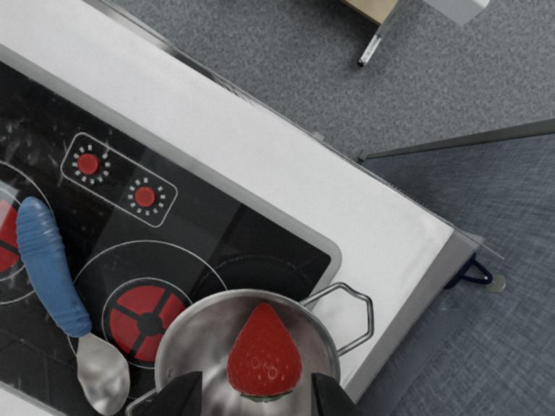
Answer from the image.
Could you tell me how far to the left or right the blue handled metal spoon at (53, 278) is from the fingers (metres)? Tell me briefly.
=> 0.113 m left or so.
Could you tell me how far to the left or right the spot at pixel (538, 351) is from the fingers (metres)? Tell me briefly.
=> 0.169 m right or so.
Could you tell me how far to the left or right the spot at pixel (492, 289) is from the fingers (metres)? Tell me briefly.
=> 0.178 m right or so.
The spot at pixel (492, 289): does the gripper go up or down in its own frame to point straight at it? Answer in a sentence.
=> Move the gripper up.
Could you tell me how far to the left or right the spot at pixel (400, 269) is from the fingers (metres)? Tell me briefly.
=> 0.088 m right or so.
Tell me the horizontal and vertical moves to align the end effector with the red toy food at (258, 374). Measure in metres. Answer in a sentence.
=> Shift 0.001 m right and 0.005 m up.
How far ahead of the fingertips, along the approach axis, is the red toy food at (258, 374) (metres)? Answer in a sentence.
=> I'd say 0.006 m.
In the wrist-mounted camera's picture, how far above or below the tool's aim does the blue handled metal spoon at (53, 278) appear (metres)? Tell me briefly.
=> Should be 0.047 m up.
